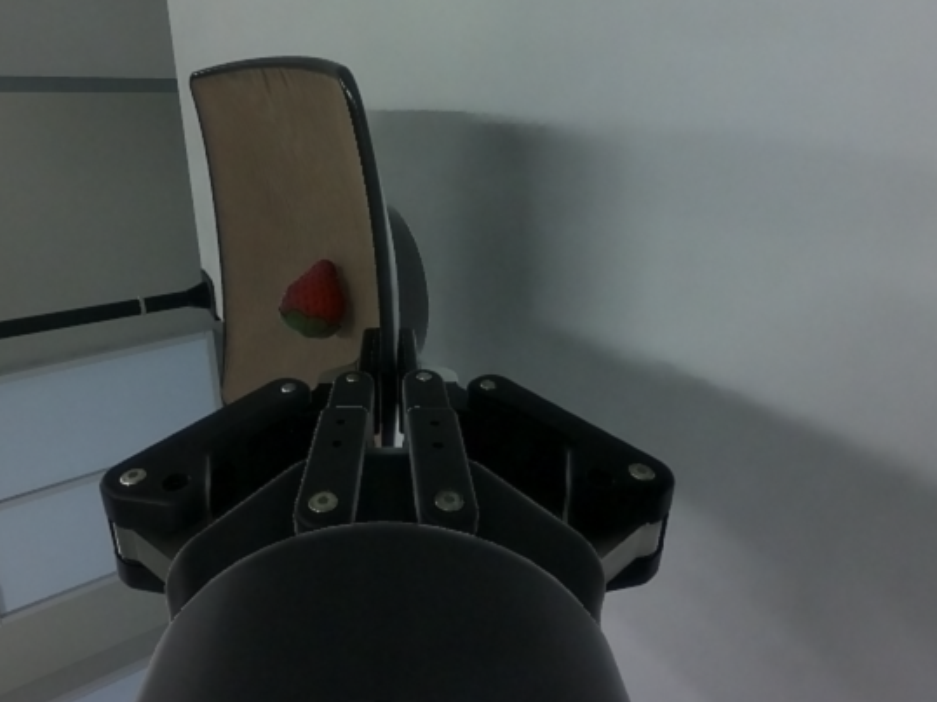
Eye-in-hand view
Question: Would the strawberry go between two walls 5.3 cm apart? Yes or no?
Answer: Yes.

